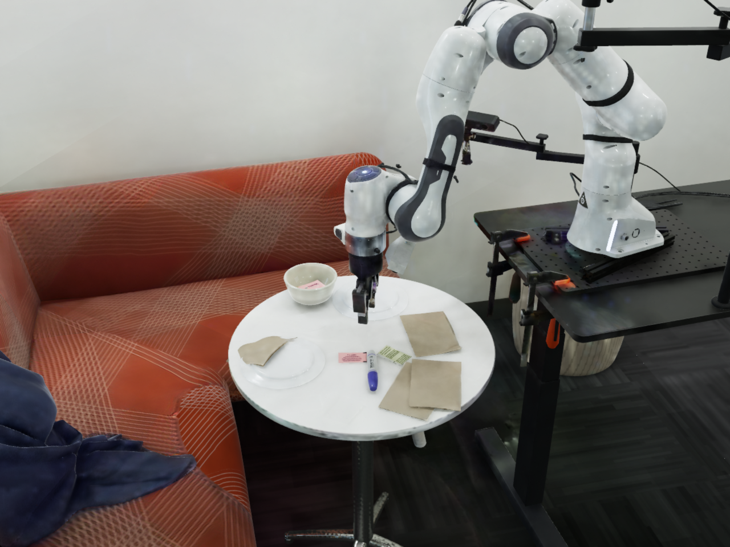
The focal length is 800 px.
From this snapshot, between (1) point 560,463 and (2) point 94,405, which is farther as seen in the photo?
(1) point 560,463

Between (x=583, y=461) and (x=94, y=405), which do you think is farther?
(x=583, y=461)

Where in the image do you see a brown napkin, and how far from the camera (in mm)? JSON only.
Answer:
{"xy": [433, 338], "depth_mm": 1840}

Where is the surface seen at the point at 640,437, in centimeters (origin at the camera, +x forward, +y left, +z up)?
(261.6, -90.3, -53.9)

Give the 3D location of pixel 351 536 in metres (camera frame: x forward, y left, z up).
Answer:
(2.151, 0.036, -0.709)

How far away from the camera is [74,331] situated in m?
2.33

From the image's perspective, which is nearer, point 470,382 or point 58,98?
point 470,382

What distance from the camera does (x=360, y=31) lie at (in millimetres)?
2519

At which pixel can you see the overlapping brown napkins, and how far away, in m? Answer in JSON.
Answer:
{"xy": [446, 385], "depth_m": 1.692}

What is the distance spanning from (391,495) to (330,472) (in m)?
0.21

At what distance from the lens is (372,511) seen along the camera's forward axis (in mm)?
2095

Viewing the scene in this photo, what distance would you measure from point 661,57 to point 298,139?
130.9 cm

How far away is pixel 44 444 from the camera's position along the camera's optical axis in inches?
67.85

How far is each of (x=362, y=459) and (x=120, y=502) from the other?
57.7cm

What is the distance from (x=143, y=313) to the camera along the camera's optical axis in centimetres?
241.8

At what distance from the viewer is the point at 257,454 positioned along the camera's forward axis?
8.386ft

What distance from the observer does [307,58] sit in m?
2.53

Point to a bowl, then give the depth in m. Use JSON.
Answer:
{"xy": [310, 297], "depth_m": 1.927}

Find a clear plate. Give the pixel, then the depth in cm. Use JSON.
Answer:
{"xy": [303, 354], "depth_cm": 177.8}

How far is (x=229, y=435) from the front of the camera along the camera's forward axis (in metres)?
1.97

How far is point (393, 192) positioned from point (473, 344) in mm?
422
